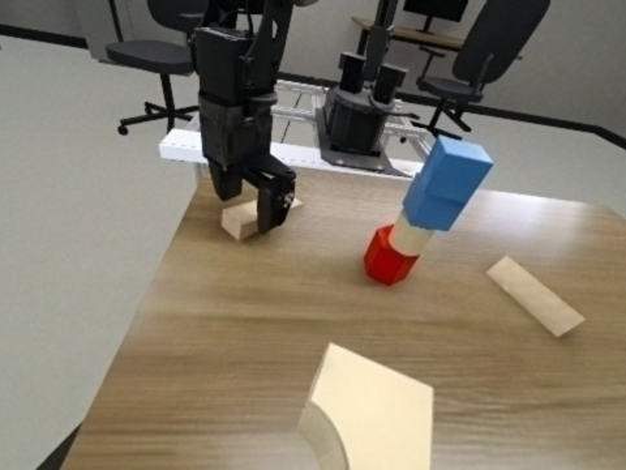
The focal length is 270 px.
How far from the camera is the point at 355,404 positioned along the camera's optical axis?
64mm

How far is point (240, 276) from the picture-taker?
231mm

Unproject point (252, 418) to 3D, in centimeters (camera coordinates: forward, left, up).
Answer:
(15.9, 3.6, -10.7)

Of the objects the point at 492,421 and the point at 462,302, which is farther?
the point at 462,302

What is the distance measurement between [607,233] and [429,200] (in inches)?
15.42

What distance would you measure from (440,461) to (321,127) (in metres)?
0.500

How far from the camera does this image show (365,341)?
20.6cm

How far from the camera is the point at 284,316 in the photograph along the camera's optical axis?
0.689ft

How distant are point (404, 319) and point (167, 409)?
17.7cm

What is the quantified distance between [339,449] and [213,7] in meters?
0.224

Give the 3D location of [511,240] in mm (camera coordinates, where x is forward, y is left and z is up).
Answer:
(335, -243, -8)

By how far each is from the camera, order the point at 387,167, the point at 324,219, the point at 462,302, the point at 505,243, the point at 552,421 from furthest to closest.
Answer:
the point at 387,167 → the point at 505,243 → the point at 324,219 → the point at 462,302 → the point at 552,421

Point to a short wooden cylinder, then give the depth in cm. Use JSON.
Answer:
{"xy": [415, 240], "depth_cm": 21.1}

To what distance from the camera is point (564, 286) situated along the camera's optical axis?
0.947 ft

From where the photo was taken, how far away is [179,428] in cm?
15.0

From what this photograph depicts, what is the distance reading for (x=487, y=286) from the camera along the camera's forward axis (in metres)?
0.270

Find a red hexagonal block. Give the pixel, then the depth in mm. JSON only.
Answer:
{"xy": [390, 270], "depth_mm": 237}

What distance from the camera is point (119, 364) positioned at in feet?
0.549

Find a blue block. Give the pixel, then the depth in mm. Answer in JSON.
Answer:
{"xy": [457, 182], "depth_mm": 172}

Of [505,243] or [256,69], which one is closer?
[256,69]
